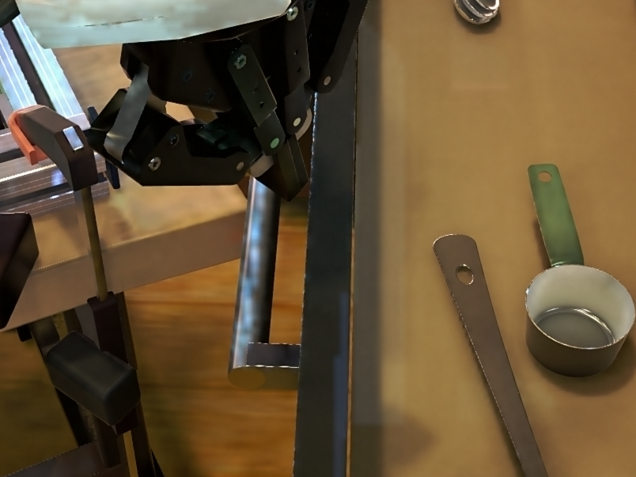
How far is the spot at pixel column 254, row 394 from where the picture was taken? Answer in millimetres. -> approximately 1485 mm
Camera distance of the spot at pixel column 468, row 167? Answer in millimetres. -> approximately 699 mm
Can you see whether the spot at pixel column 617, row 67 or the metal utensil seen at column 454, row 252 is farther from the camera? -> the spot at pixel column 617, row 67
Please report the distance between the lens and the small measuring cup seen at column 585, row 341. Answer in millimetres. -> approximately 608 mm
